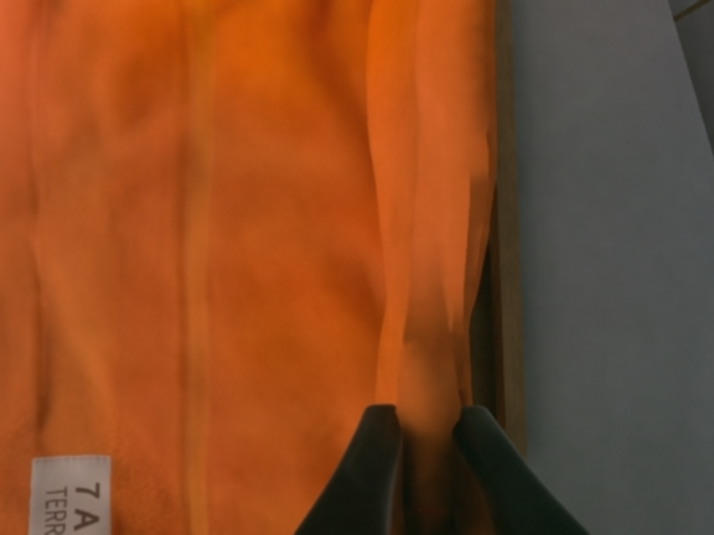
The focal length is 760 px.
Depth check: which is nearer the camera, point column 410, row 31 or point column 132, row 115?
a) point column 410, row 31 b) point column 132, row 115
a) point column 410, row 31
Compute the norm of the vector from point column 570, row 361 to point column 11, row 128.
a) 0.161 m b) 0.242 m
b) 0.242 m
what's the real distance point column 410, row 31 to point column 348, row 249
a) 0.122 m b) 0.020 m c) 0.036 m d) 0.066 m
a) 0.122 m
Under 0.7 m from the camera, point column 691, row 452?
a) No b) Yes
b) Yes
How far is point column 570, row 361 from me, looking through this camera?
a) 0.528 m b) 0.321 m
b) 0.321 m
